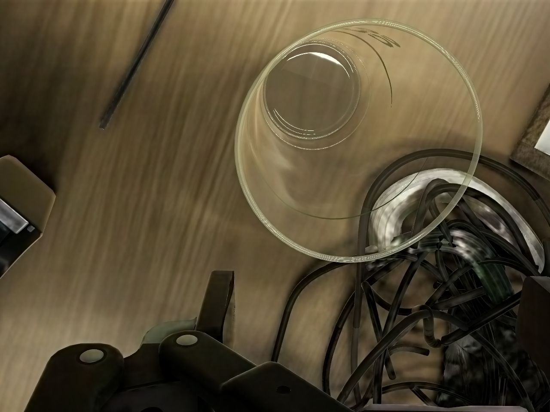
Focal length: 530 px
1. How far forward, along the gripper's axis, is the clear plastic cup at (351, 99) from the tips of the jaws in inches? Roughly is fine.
6
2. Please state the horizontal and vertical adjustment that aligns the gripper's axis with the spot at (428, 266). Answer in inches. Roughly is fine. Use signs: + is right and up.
(3, -2)
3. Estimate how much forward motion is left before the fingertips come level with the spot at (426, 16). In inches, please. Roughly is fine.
6
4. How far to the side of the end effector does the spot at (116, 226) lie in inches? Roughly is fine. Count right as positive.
-5
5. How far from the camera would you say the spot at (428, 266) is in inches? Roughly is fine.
13
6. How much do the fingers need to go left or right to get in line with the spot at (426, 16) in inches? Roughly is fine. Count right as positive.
2
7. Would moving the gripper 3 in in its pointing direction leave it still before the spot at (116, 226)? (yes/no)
yes
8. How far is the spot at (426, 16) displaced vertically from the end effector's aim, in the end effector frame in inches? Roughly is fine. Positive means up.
3
